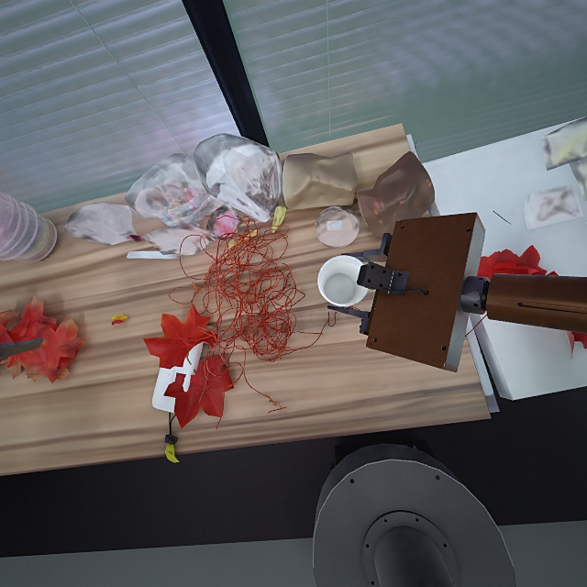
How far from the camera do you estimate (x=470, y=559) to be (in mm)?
718

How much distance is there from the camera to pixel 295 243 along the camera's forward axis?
54.8 cm

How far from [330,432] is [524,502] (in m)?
1.107

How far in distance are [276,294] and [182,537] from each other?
1.308 m

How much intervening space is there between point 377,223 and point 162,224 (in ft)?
1.559

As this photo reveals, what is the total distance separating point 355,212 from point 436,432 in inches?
40.40

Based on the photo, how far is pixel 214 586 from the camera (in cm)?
109.1

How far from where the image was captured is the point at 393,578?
61.7 centimetres

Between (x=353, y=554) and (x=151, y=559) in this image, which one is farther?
(x=151, y=559)

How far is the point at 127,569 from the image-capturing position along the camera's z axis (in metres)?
1.156

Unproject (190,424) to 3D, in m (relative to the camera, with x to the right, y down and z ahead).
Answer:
(-0.197, 0.250, 0.503)

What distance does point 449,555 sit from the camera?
71.9cm

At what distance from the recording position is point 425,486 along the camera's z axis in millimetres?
769

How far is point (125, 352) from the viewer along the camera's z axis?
55.5cm

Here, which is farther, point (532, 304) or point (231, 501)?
point (231, 501)

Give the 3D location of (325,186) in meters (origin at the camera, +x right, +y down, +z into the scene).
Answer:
(0.062, -0.210, 0.516)

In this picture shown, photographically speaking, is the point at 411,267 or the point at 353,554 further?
the point at 353,554

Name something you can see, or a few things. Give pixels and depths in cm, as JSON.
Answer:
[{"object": "maple leaves", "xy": [37, 364], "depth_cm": 55.8}, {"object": "dark brown crumpled sheet", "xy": [397, 194], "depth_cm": 46.6}, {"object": "clear plastic bag", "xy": [219, 171], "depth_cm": 48.0}, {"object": "white cup", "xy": [335, 282], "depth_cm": 44.0}, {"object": "clear plastic lid", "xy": [345, 220], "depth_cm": 54.1}]
